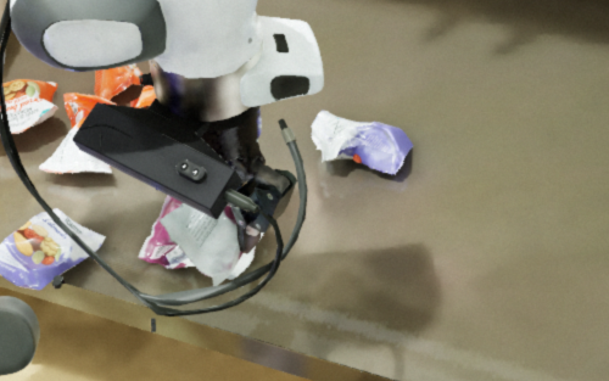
Q1. Say the depth of the purple snack pack seen at (x=330, y=133).
A1. 1.51 metres from the camera.

Q2. Along the viewing direction, how far away is point (x=76, y=163)?
A2. It's about 1.53 metres away.

Q3. Say the depth of point (x=322, y=106).
A3. It's about 1.57 metres away.

Q4. Give the depth of point (x=541, y=231) relative to the camera.
A4. Point (x=541, y=231) sits about 1.42 metres away.

